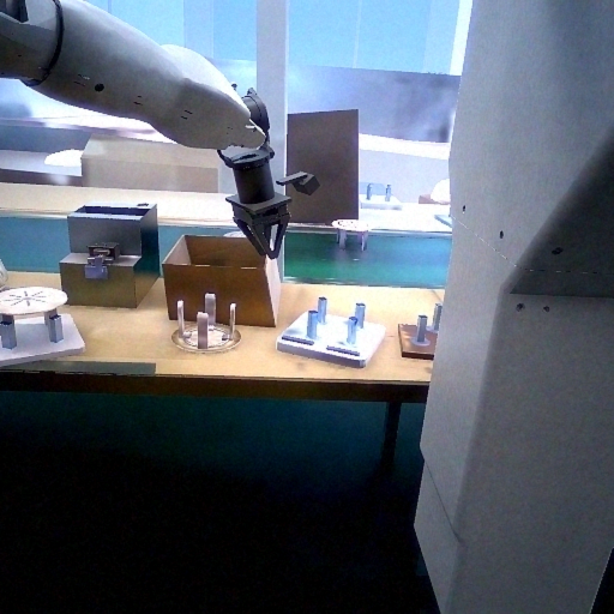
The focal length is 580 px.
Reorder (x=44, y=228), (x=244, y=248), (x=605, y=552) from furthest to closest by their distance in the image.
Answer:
(x=44, y=228) → (x=244, y=248) → (x=605, y=552)

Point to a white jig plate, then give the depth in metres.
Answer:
(335,335), 0.922 metres

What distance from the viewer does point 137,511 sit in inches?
64.60

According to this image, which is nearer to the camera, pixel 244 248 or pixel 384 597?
pixel 244 248

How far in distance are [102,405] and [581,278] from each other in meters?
1.978

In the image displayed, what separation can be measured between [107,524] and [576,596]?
51.68 inches

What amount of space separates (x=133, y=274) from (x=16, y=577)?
36.65 inches

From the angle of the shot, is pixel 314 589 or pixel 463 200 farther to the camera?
pixel 314 589

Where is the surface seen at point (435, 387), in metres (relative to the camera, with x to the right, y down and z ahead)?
(0.147, 0.092, 0.657)

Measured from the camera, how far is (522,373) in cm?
51.2

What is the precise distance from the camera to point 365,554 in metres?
1.545

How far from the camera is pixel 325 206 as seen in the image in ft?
5.345

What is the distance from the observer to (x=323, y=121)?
1543 millimetres

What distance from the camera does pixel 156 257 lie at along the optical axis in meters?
1.136

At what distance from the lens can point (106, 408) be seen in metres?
2.124

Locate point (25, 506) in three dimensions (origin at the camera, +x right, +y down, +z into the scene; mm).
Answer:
(-796, 565, 1631)

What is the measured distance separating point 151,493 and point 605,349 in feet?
4.920

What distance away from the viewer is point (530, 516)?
1.883 feet
